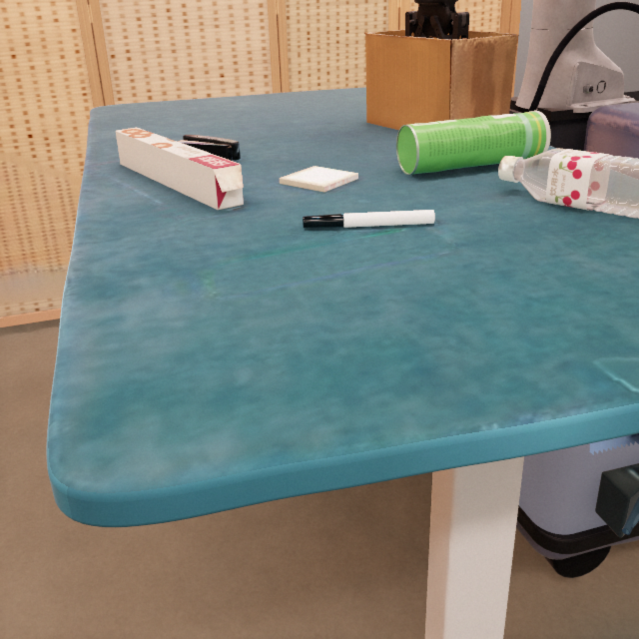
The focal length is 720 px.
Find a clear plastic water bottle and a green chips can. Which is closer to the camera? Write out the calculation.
Clear plastic water bottle: at (612, 183), depth ≈ 79.3 cm
Green chips can: at (478, 135), depth ≈ 98.4 cm
Comparison: 79.3 < 98.4
Answer: clear plastic water bottle
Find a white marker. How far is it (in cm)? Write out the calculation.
Location: (379, 216)
Endpoints: (343, 220), (435, 216)
Apparent size = √((435 − 343)² + (220 − 216)²) = 92 px
Physical size ≈ 10.3 cm
Distance from the camera = focal length × physical size ÷ apparent size = 720 × 10.3 ÷ 92 = 80.6 cm
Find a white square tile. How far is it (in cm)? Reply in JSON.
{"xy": [321, 175], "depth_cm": 98.3}
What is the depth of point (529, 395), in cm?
48.2
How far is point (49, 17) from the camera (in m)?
1.911
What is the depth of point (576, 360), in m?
0.522
